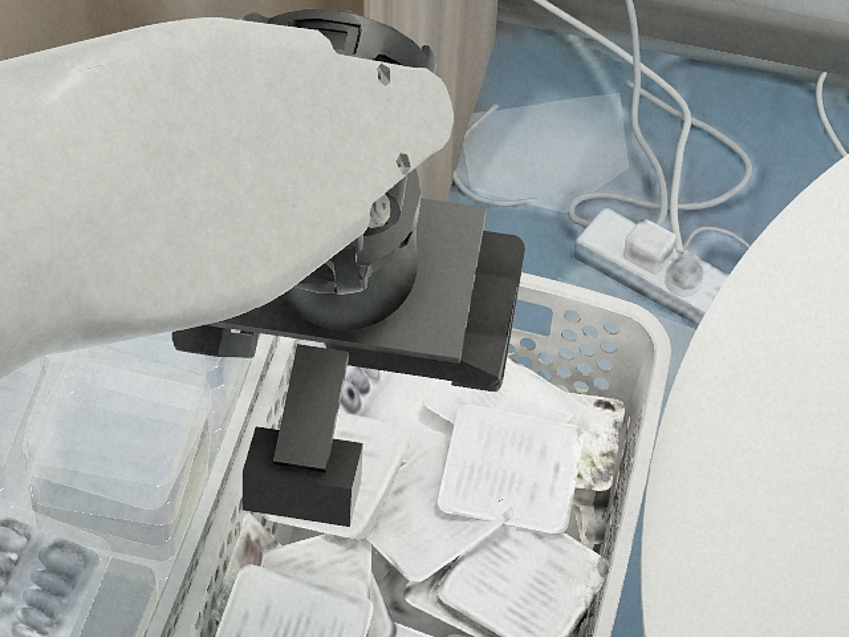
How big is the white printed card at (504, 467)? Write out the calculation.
Physical span ≈ 6.4 cm
Edges: (447, 457), (575, 481)
Span in pixels = √((575 − 447)² + (481 − 457)²) = 130 px
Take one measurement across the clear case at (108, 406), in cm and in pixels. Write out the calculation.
Physical span ≈ 7.4 cm
Edges: (37, 394), (192, 422)
Span in pixels = √((192 − 37)² + (422 − 394)²) = 158 px
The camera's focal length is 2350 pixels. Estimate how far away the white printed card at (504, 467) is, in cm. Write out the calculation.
Distance = focal length × physical span / span in pixels = 2350 × 6.4 / 130 = 115.7 cm
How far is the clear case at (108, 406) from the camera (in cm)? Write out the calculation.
Distance = focal length × physical span / span in pixels = 2350 × 7.4 / 158 = 110.1 cm
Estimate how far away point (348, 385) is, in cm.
119.4
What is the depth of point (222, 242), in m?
0.705
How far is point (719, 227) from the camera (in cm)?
231.5
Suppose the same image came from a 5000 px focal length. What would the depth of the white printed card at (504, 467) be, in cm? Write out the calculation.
Distance = focal length × physical span / span in pixels = 5000 × 6.4 / 130 = 246.2 cm
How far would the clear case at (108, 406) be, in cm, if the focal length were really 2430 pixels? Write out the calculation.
Distance = focal length × physical span / span in pixels = 2430 × 7.4 / 158 = 113.8 cm
